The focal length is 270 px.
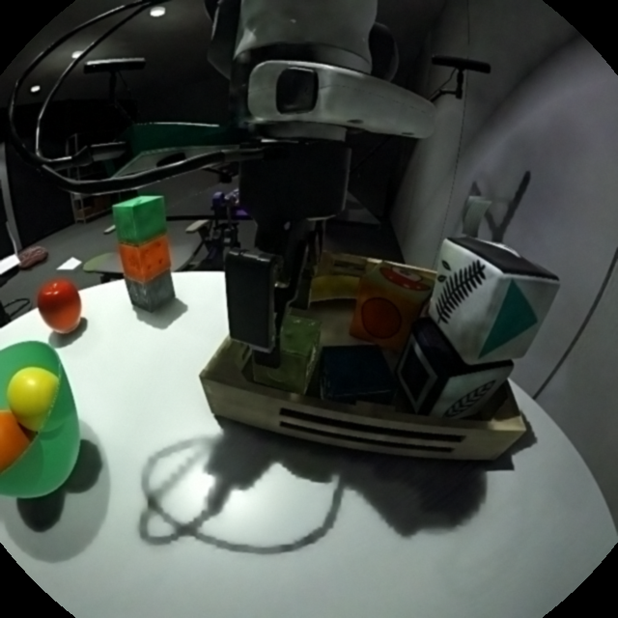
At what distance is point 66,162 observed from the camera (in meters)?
0.08

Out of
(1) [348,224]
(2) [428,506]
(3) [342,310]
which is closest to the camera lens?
(2) [428,506]

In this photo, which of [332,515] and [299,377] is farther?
[299,377]

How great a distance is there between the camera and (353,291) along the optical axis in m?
0.38

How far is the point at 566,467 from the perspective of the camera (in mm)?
158

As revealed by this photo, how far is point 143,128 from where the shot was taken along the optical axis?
101 mm

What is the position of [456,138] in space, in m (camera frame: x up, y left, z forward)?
(1.047, -0.905, 1.230)

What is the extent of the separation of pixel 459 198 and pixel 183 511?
1.61 metres

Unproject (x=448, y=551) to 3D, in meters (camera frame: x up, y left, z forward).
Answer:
(-0.185, -0.106, 0.123)

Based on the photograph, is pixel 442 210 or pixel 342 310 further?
pixel 442 210

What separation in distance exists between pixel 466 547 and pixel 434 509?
4.8 centimetres

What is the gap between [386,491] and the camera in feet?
0.57

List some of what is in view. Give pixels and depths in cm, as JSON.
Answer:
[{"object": "orange block", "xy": [153, 251], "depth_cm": 31.6}, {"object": "green block", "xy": [150, 224], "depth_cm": 29.4}, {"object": "grey block", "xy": [156, 296], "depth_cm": 35.0}, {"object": "red fruit", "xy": [57, 299], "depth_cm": 24.7}]

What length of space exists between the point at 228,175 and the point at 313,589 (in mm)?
1330

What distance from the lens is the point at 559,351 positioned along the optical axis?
0.43m

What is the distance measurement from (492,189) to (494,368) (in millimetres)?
1042

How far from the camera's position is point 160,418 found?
212 millimetres

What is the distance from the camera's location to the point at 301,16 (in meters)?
0.08
